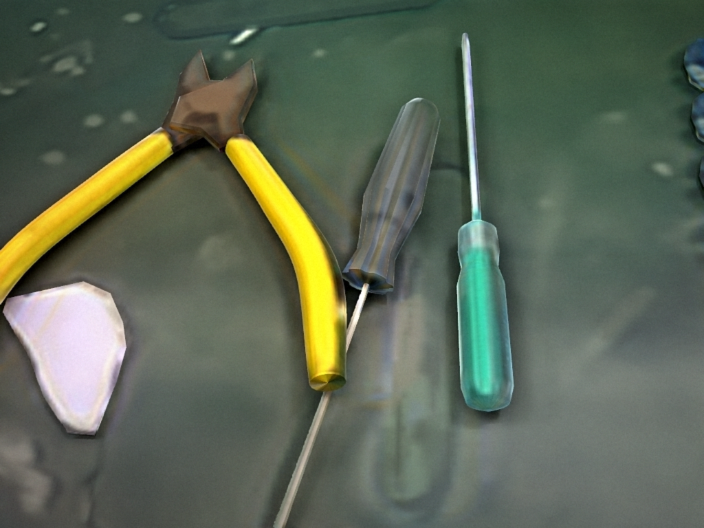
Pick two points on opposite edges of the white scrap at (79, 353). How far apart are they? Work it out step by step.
True span: about 2.5 cm
Edge pixels: (35, 375), (124, 332)
Span in the image = sqrt((124 - 35)^2 + (375 - 332)^2) = 99 px
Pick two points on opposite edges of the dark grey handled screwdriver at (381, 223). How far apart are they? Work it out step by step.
True span: about 1.4 cm
Edge pixels: (361, 216), (409, 233)
Span in the image = sqrt((409 - 361)^2 + (233 - 216)^2) = 51 px
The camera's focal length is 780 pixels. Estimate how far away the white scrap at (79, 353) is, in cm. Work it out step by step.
Distance from the camera = focal length * true span / span in the image = 780 * 2.5 / 99 = 19.7 cm
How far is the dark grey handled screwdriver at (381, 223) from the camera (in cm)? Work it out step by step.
Distance from the camera = focal length * true span / span in the image = 780 * 1.4 / 51 = 21.4 cm
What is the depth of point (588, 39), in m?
0.253
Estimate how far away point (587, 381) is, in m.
0.194
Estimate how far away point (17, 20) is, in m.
0.281
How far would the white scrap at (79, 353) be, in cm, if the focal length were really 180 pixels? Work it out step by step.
Distance from the camera = focal length * true span / span in the image = 180 * 2.5 / 99 = 4.5 cm
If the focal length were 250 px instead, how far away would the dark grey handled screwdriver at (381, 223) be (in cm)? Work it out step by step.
Distance from the camera = focal length * true span / span in the image = 250 * 1.4 / 51 = 6.9 cm
